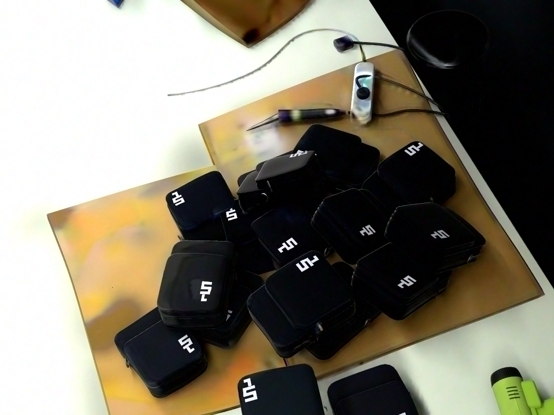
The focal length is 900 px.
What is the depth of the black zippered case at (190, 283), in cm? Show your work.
Actual size ≈ 13.8 cm
Endpoints: (161, 282), (231, 286)
Size in pixels = √((231 - 161)² + (286 - 282)²) = 70 px
Depth = focal length · actual size / size in pixels = 900 · 13.8 / 70 = 177.4 cm
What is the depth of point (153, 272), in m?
1.935
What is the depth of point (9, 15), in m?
2.535
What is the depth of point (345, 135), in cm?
205.0
